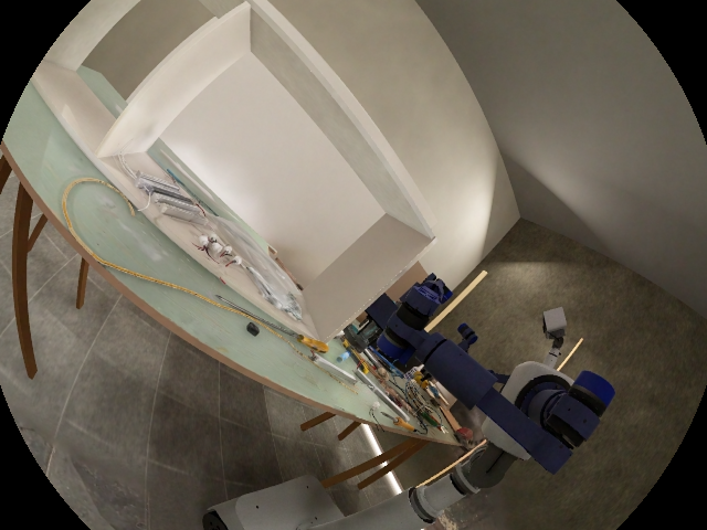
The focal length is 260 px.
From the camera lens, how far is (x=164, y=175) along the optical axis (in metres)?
0.579

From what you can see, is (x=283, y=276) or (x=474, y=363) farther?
(x=283, y=276)

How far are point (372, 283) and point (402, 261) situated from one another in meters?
0.109

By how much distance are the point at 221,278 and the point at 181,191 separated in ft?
1.118

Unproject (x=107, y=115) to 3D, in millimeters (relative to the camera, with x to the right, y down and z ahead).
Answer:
(-729, -444, 414)

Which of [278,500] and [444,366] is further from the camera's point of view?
[278,500]

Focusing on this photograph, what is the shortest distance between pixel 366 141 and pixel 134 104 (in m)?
0.516

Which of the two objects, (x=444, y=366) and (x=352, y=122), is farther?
(x=352, y=122)

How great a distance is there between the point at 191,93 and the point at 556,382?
1.200 metres

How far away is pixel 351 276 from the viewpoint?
2.750ft

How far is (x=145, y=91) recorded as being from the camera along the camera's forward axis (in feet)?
0.984

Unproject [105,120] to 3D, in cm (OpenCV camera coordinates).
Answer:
(-69.1, -40.2, 39.2)

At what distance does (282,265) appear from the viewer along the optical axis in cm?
104.4

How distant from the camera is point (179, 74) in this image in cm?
35.7

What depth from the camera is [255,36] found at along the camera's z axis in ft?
1.404

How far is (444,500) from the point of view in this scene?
1.651ft

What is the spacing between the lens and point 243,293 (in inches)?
22.52
